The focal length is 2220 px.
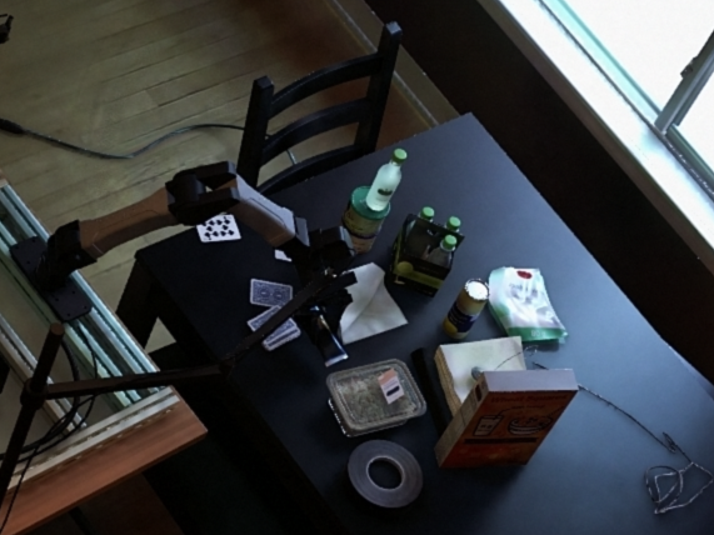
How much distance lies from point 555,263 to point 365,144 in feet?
1.63

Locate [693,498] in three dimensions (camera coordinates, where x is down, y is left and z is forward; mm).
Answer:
(478, -697, 4578)

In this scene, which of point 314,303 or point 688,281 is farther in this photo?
point 688,281

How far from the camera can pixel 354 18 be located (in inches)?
243.55

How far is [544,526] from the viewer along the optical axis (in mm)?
4439

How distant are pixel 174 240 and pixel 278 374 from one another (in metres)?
0.37

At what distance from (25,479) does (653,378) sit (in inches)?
55.76

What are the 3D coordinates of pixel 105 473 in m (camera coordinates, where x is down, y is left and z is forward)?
(0.392, 0.479, 4.230)

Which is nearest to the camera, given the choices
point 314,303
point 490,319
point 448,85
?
point 314,303

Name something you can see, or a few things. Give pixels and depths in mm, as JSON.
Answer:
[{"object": "black chair", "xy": [254, 158], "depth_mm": 4637}, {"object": "orange box", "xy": [502, 434], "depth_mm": 4384}, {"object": "cable", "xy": [9, 126], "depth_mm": 5582}, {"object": "snack bar wrapper", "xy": [328, 349], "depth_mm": 4484}]

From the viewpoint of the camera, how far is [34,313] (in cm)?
439.5

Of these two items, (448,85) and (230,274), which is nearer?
(230,274)

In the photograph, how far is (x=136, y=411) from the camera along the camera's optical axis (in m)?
4.30

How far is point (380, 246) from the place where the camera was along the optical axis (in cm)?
474.8

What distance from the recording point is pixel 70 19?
589.1 centimetres

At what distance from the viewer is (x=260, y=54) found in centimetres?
603.2

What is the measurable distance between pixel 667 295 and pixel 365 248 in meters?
1.18

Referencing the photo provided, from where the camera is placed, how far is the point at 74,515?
4880mm
